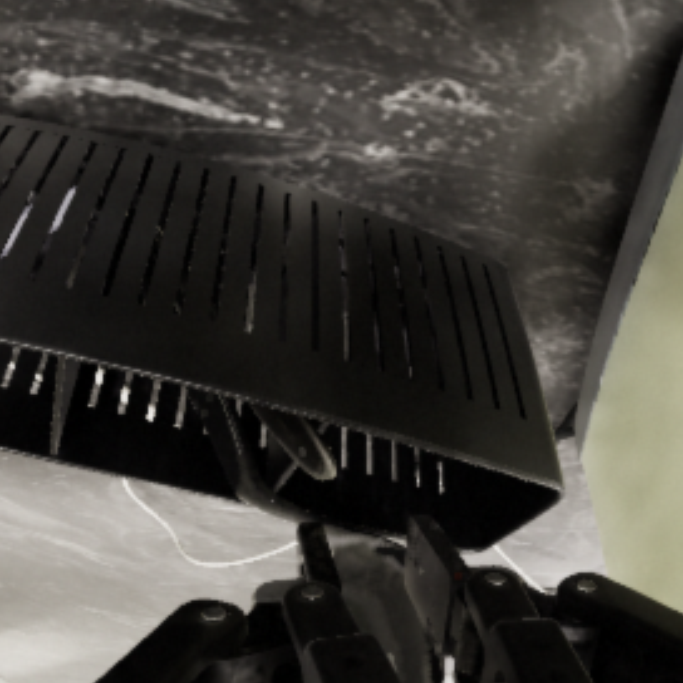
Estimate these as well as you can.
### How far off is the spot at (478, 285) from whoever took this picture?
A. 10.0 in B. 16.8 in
A. 10.0 in

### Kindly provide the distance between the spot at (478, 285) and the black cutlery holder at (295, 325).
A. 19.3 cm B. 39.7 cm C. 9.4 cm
C. 9.4 cm

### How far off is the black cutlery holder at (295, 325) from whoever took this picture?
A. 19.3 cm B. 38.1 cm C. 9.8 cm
A. 19.3 cm

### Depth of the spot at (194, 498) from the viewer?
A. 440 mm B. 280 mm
A. 440 mm

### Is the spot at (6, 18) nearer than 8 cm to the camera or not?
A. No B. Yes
A. No

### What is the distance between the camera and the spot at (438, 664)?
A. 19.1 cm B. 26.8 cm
A. 19.1 cm

